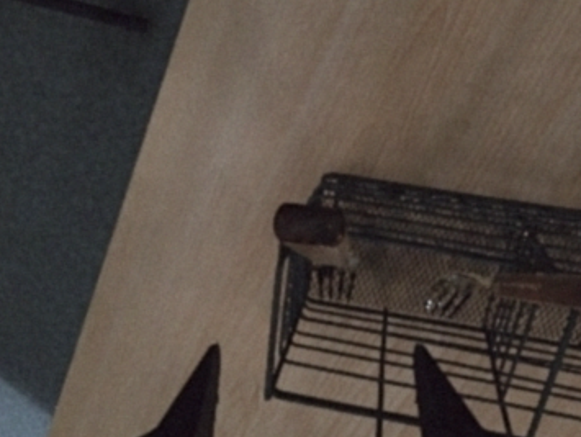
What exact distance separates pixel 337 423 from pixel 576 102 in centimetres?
25.4

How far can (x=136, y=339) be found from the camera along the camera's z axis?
403 mm

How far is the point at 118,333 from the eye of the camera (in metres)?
0.404

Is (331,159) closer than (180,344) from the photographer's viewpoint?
Yes

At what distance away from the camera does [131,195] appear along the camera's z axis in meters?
0.370

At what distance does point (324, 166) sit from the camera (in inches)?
13.47

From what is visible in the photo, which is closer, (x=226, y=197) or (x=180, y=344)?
(x=226, y=197)

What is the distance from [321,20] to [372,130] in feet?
0.211

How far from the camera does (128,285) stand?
15.37 inches

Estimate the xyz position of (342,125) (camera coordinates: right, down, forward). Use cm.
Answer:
(3.0, -5.2, 33.3)

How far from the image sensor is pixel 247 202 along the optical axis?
1.172 ft

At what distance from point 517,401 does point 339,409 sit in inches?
7.26

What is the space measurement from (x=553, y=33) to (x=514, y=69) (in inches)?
0.95

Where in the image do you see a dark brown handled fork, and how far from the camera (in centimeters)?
(331, 241), 13.6 centimeters

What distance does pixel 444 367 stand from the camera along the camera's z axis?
36.6 cm

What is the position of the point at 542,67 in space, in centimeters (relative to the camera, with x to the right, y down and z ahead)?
(13.2, -7.8, 30.6)

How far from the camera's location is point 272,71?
0.332 m

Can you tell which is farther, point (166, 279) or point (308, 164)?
point (166, 279)
